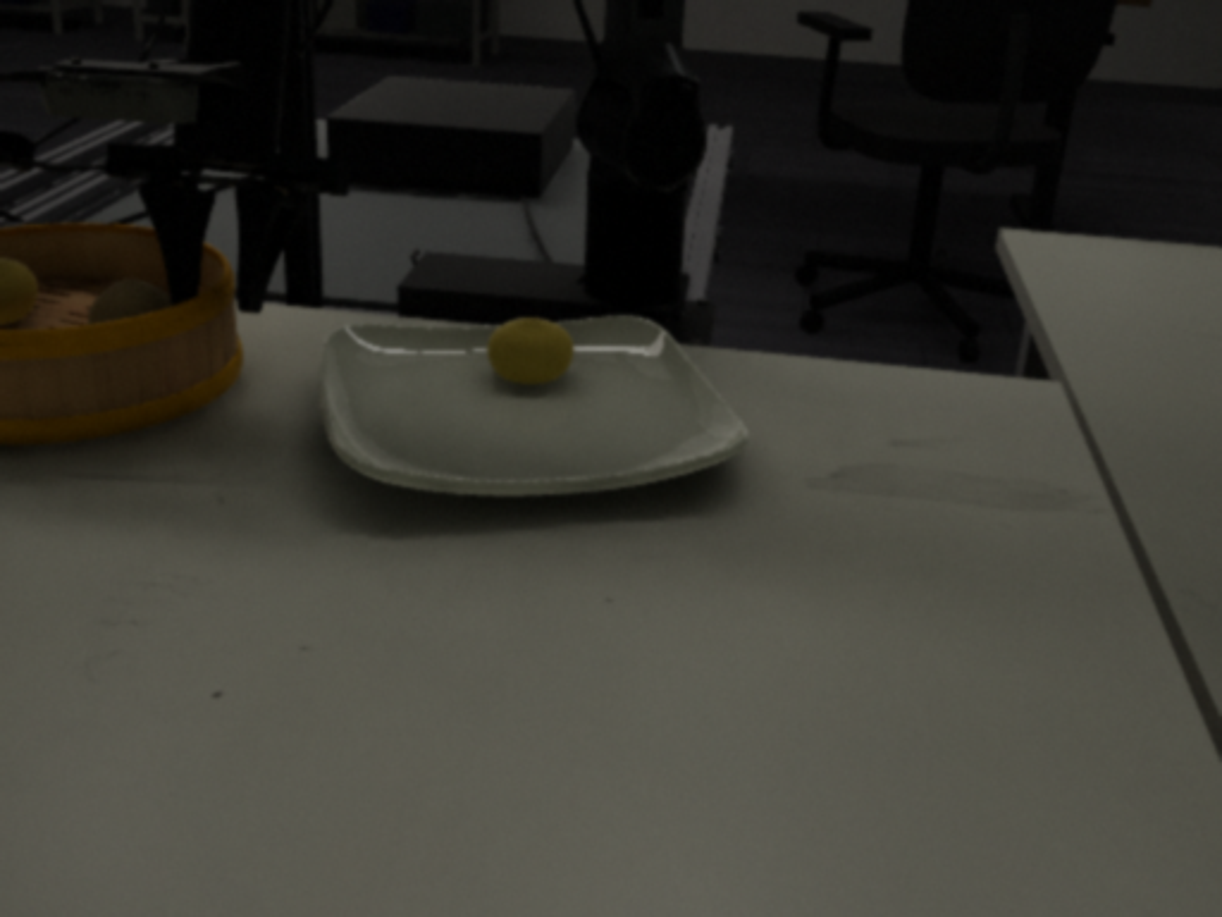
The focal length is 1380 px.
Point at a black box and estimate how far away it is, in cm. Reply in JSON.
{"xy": [440, 156], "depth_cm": 145.0}
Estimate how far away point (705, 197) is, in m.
1.429
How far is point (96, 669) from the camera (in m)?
0.579
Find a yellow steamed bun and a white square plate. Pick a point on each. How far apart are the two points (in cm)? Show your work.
Yellow steamed bun: at (533, 364), depth: about 85.2 cm
White square plate: at (485, 445), depth: about 78.2 cm
Gap in the image plane: about 5.6 cm
Depth gap = 85.2 - 78.2 = 7.0 cm
Total distance = sqrt(gap in the image plane^2 + depth gap^2) = sqrt(5.6^2 + 7.0^2) = 9.0 cm
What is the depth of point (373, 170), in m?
1.465
